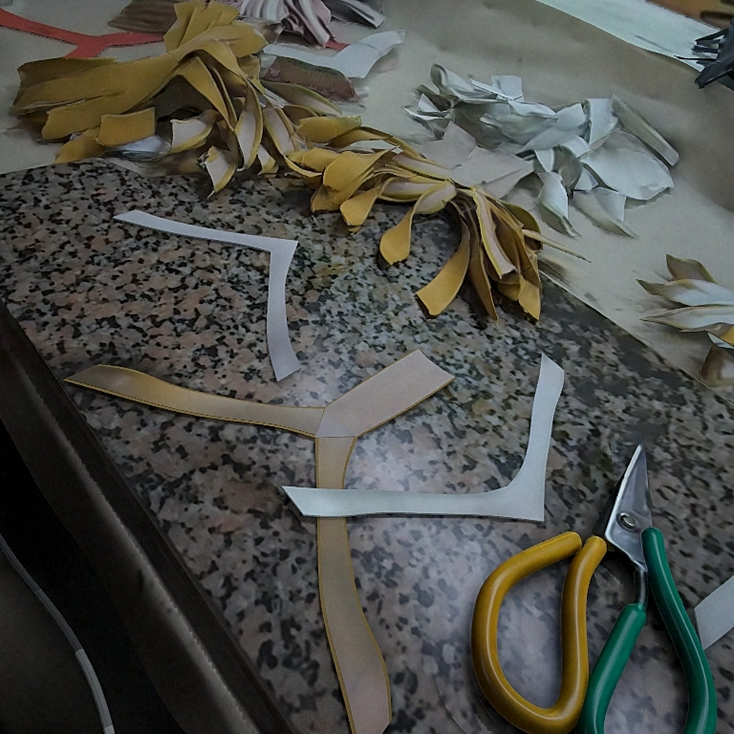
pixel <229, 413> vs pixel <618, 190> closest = Pixel <229, 413>
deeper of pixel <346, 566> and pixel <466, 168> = Pixel <466, 168>
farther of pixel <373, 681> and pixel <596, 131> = Pixel <596, 131>
